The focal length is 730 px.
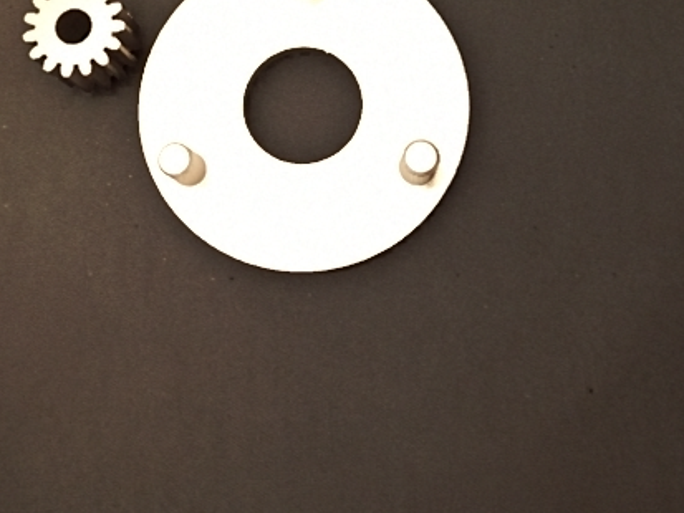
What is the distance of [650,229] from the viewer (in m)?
0.30

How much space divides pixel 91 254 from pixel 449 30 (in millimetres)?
179

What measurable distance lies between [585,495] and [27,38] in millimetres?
286

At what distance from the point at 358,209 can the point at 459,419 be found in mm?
92

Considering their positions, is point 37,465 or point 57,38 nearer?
point 57,38

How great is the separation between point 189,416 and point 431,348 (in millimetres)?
102

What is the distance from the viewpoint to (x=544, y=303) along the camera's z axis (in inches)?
11.95

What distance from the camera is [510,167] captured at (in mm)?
305

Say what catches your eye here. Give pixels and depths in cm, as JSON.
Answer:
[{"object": "silver carrier plate", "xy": [192, 163], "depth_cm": 27.6}]

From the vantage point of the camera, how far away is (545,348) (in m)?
0.30

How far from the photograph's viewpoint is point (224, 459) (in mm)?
304

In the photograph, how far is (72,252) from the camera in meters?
0.31

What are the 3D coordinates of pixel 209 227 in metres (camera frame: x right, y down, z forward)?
(-0.054, -0.012, 0.299)

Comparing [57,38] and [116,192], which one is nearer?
[57,38]

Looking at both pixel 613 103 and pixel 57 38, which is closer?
pixel 57 38

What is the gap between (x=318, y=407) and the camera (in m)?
0.30

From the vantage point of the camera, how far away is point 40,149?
310mm

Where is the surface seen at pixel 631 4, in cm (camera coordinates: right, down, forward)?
(12.4, -10.8, 30.6)
